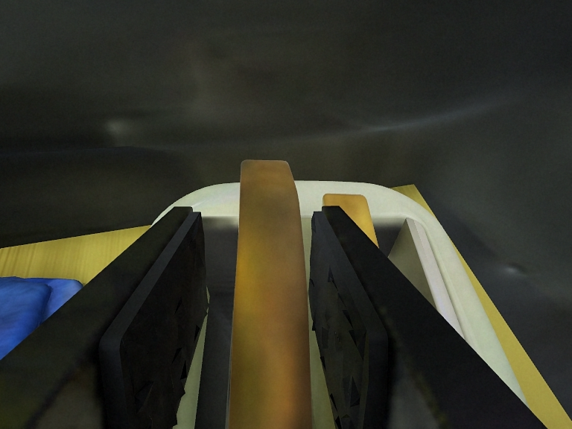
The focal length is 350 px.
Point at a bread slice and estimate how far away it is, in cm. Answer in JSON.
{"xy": [262, 359], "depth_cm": 6.4}
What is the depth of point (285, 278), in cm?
7.1
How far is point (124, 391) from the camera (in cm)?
3.4
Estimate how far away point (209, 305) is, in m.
0.194
